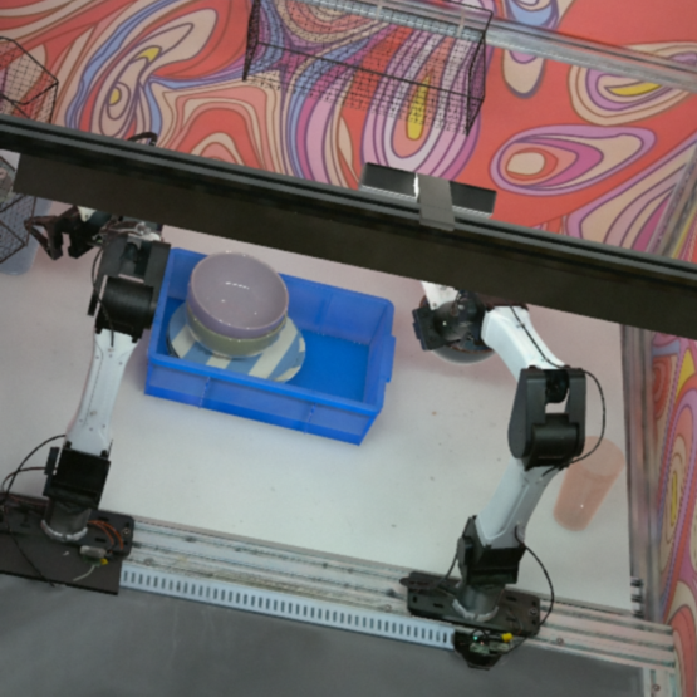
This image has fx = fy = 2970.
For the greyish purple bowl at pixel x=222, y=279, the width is 16 cm.
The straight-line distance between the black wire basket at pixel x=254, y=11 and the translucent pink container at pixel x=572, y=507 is 89 cm.
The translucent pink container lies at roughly 447 cm from the camera.
